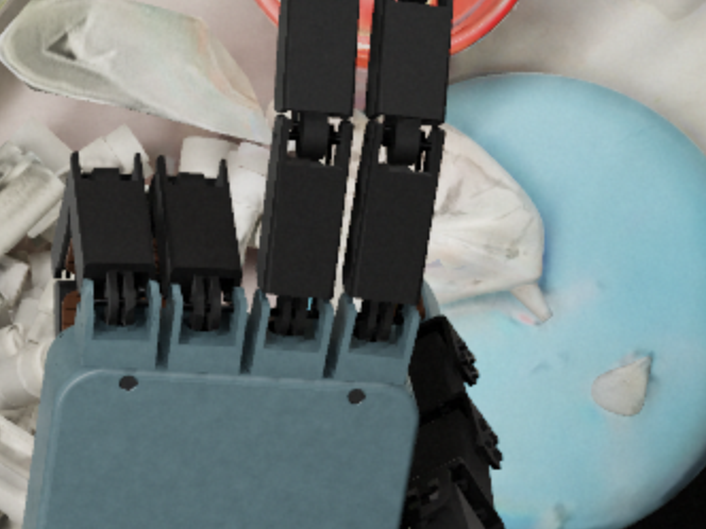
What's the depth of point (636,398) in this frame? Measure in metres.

Around 1.8 m.

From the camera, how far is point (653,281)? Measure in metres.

Estimated at 1.8 m.

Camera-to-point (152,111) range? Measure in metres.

Its depth is about 1.8 m.

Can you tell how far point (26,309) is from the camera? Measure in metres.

Close to 1.8 m.

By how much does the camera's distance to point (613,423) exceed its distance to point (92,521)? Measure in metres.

Something like 0.4 m.

